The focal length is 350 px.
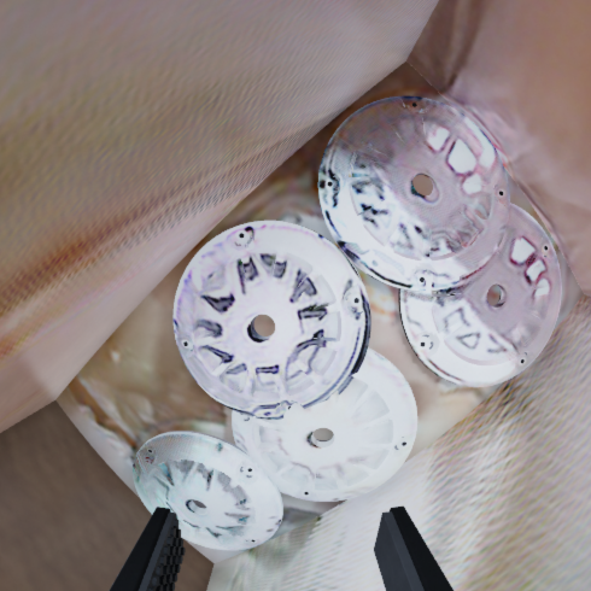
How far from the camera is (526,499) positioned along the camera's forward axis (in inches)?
5.65

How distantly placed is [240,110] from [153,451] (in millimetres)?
267

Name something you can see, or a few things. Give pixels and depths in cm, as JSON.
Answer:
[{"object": "white disc", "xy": [339, 322], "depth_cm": 22.1}]

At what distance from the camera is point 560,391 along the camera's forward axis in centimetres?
18.5

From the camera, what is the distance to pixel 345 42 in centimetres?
11.9

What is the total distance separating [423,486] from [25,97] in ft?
0.941

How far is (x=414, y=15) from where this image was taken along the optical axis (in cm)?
13.5

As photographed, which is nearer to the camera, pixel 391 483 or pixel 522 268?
pixel 522 268

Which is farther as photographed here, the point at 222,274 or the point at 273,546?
the point at 273,546

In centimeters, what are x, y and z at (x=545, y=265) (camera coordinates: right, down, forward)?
(18.6, -1.9, 21.0)

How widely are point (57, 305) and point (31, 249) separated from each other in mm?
54

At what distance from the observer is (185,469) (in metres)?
0.245

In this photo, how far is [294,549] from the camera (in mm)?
243

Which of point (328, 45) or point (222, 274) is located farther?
point (222, 274)

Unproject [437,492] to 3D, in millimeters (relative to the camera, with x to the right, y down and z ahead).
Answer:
(100, 138, 202)

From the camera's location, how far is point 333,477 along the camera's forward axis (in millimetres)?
241

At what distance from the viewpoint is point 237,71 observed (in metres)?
0.087

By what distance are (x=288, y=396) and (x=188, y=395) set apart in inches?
3.39
